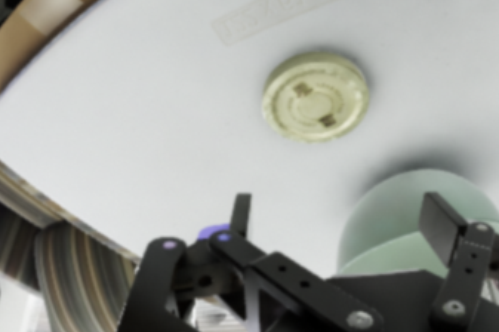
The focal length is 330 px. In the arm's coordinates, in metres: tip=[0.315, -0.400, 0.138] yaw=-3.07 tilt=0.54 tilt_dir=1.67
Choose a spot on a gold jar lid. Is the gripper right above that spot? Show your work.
Gold jar lid: pixel (289, 95)
Spot straight below the gripper: (323, 123)
Gap right in the image ≈ -0.022 m
Gap up in the image ≈ 0.023 m
Image right, in the arm's axes = (cos(yaw), sin(yaw)) = (cos(-3.07), sin(-3.07)) = (-0.997, -0.072)
Image up, in the arm's axes = (-sin(yaw), cos(yaw)) = (0.072, -0.997)
Move = gap right × image right + gap up × image up = -0.022 × (-0.997, -0.072) + 0.023 × (0.072, -0.997) = (0.024, -0.021) m
Goal = tip + move = (0.315, -0.400) + (0.024, -0.021) = (0.339, -0.421) m
Distance to move = √(0.024² + (-0.021)²) = 0.032 m
Lined up (within 0.02 m)? 0.032 ≥ 0.02, so no
